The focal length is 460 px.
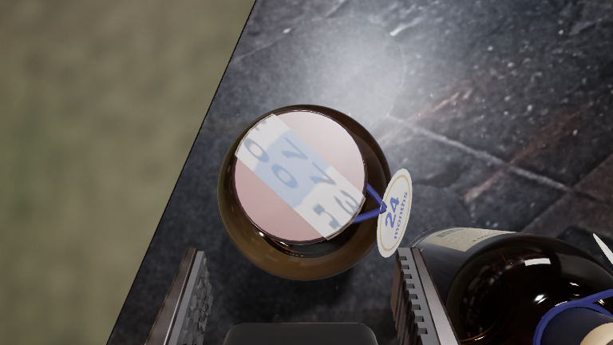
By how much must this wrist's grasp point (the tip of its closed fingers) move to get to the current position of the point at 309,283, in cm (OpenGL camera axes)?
(0.3, -5.6, -22.4)

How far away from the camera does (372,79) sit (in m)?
0.39

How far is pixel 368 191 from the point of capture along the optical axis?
0.21m

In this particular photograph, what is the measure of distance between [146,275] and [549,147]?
350 millimetres

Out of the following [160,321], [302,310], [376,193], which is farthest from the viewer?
[302,310]

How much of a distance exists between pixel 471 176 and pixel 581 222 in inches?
3.80

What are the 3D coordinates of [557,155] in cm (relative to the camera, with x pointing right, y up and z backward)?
(20.8, 1.4, -38.3)

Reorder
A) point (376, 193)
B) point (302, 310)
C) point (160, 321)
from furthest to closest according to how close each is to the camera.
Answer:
point (302, 310), point (376, 193), point (160, 321)

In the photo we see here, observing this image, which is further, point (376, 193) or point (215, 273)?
point (215, 273)

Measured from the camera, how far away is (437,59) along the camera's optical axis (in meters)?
0.39

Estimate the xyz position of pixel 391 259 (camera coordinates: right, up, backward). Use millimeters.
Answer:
(70, -71, -377)

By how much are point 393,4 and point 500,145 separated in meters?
0.15

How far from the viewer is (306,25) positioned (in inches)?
15.58

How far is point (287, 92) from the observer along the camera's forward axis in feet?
1.28

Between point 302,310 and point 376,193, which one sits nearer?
point 376,193

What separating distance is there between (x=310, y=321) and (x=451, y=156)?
17.8 centimetres

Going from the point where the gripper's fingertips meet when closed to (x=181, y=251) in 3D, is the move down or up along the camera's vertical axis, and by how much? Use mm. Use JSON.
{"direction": "down", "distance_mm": 31}

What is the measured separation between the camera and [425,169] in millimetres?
383

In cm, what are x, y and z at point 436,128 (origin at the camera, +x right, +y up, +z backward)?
(10.9, 3.6, -38.6)

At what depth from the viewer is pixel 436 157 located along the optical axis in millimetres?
384

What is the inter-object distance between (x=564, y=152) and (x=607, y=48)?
98 millimetres

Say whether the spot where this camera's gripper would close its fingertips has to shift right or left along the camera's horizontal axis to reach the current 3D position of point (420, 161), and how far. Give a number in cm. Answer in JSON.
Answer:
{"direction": "right", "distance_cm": 9.6}

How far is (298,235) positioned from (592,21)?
382 mm

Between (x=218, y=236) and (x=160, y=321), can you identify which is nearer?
(x=160, y=321)

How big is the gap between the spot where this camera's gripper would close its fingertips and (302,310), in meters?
0.24

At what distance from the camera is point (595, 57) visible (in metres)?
0.39

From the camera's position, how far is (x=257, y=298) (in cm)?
37.6
